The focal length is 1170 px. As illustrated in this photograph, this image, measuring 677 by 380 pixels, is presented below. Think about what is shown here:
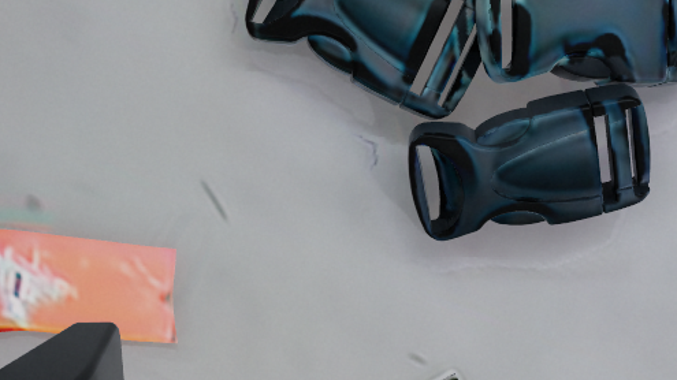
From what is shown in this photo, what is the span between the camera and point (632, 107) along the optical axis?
218 millimetres

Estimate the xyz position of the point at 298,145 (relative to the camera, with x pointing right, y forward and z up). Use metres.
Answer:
(-0.008, 0.237, 0.009)

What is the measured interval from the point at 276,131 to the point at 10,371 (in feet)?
0.477

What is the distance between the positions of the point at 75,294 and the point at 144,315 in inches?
0.57

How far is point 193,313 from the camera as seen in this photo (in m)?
0.237

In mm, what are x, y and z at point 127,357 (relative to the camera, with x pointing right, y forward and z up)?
(-43, 237, -34)

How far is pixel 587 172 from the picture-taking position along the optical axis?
0.221m

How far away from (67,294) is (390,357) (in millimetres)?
67

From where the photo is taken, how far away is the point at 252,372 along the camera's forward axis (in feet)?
0.780

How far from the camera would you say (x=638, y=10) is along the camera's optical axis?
0.226m

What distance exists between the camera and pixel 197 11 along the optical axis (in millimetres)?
235

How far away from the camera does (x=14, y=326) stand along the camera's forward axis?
0.234m

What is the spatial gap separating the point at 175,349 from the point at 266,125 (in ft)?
0.162

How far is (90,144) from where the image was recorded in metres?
0.235

